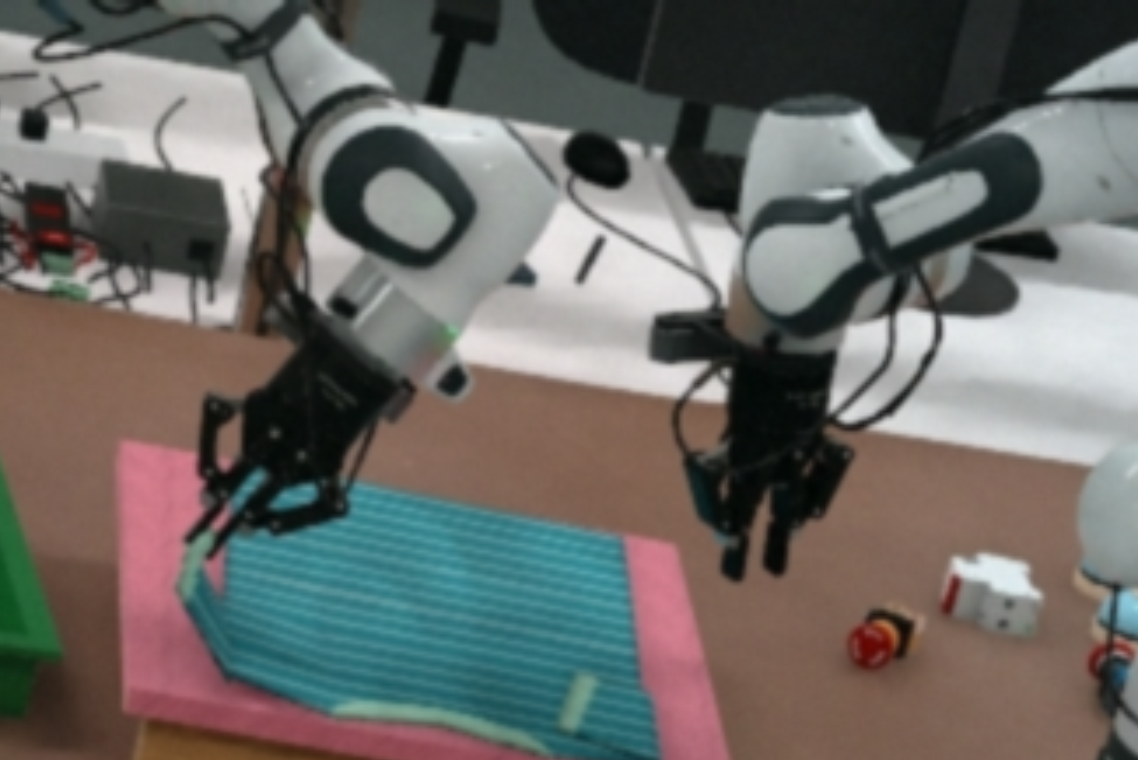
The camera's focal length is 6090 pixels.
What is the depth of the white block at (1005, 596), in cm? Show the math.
Physical size ≈ 8.0 cm
Opposite edges: (946, 583), (1042, 604)
Size in the image = √((1042 − 946)² + (604 − 583)²) = 98 px
Depth = focal length × physical size ÷ size in the image = 6090 × 8.0 ÷ 98 = 497.1 cm
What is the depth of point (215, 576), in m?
4.450
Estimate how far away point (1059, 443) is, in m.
5.407
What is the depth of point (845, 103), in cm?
432.9
